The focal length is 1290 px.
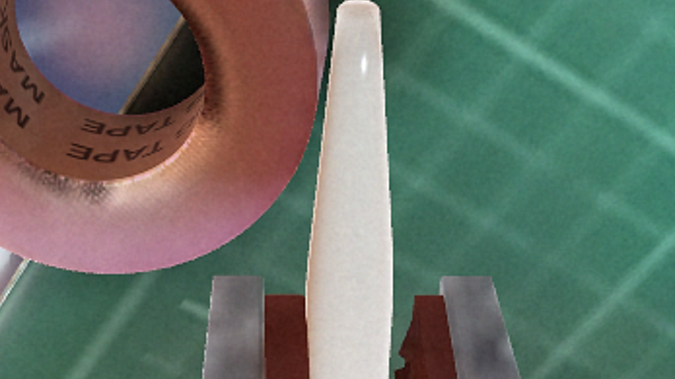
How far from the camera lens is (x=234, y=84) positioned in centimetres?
12.4

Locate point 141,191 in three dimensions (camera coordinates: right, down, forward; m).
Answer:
(-0.020, 0.000, 0.130)

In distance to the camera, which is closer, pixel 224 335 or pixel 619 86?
pixel 224 335

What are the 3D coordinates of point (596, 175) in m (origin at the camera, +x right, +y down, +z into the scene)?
(0.030, -0.002, 0.152)

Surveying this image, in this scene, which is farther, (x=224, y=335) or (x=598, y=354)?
(x=598, y=354)

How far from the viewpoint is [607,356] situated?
16.6 centimetres

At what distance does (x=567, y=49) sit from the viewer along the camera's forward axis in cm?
14.3

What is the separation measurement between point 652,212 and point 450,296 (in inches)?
2.74

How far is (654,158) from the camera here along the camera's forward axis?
15.1 cm

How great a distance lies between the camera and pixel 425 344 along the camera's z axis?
8.8 centimetres

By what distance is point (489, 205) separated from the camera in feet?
0.502

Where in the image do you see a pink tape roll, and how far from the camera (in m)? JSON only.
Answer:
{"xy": [94, 212], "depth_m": 0.132}

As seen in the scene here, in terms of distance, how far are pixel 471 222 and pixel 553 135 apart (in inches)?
0.57

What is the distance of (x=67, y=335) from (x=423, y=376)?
3.33 inches

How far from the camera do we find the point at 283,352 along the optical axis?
0.286 ft

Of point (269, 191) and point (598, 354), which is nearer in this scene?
point (269, 191)

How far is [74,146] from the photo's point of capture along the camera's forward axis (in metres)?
0.136
